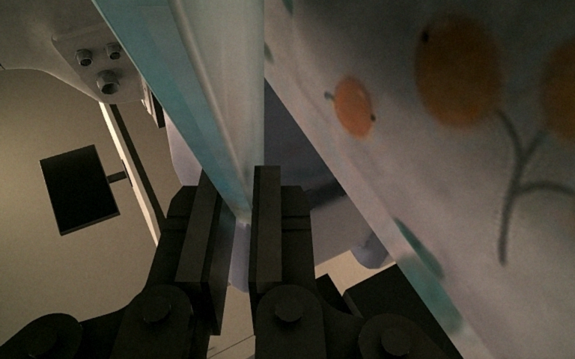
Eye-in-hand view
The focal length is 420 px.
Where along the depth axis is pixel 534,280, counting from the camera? around 10.8 cm
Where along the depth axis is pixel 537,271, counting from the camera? around 10.7 cm
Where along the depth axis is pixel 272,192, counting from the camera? around 10.0 cm
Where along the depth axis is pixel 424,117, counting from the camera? around 12.4 cm
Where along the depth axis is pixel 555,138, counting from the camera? around 9.0 cm
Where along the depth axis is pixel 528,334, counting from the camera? around 11.7 cm
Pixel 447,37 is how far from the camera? around 10.7 cm
